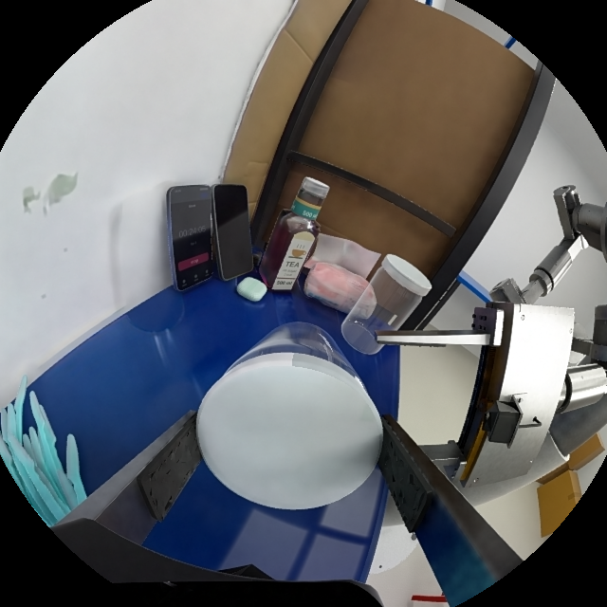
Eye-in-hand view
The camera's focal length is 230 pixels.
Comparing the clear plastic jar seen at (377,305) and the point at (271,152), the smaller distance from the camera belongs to the clear plastic jar seen at (377,305).
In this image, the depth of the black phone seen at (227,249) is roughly 36 cm.
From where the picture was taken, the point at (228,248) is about 36 cm away.
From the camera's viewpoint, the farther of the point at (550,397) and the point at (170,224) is the point at (170,224).
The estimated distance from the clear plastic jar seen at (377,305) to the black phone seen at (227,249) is 25 cm.
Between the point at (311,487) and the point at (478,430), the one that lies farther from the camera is the point at (478,430).
